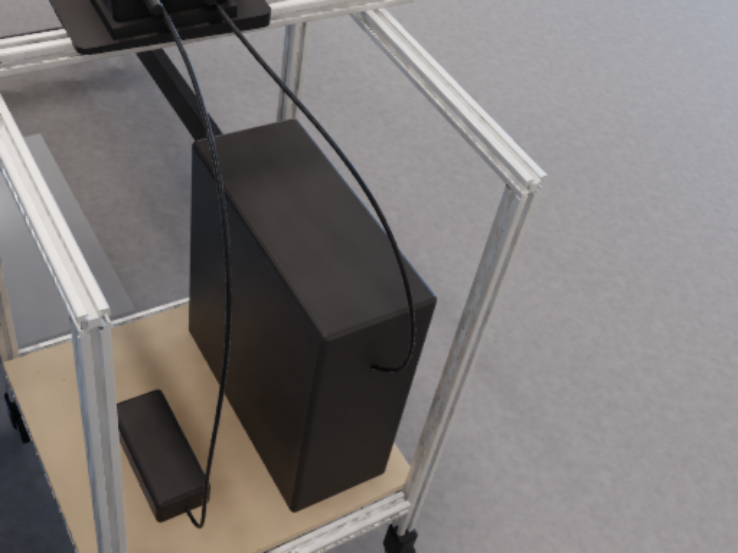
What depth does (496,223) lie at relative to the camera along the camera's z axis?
0.72 meters

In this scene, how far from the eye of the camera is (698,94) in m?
1.90

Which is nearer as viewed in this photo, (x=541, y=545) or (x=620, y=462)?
(x=541, y=545)

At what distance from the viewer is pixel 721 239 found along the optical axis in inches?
63.17

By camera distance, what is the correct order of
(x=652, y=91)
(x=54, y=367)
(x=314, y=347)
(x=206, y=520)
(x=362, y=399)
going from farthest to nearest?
(x=652, y=91)
(x=54, y=367)
(x=206, y=520)
(x=362, y=399)
(x=314, y=347)

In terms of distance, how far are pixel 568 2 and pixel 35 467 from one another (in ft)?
4.98

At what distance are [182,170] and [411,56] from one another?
2.684 ft

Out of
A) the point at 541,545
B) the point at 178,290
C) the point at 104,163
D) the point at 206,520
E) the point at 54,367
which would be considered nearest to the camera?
the point at 206,520

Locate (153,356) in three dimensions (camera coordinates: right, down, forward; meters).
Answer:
(-0.246, 0.091, 1.075)

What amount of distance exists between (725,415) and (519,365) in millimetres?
303

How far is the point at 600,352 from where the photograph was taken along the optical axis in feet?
4.55

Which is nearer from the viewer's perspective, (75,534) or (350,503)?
(75,534)

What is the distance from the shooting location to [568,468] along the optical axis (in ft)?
4.06

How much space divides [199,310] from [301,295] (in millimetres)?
285

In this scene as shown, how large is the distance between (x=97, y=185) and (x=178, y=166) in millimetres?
132

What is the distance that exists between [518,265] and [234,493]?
0.68 meters

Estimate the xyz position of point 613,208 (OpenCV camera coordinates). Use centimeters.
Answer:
(42.0, -11.8, 161.6)

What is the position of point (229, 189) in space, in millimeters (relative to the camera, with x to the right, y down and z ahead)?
(-128, -80, 863)

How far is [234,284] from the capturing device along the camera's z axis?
91.1cm

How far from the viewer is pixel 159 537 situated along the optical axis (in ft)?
3.04

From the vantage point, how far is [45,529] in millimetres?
1070

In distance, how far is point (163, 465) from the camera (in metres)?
0.94

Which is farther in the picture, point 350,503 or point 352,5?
point 350,503
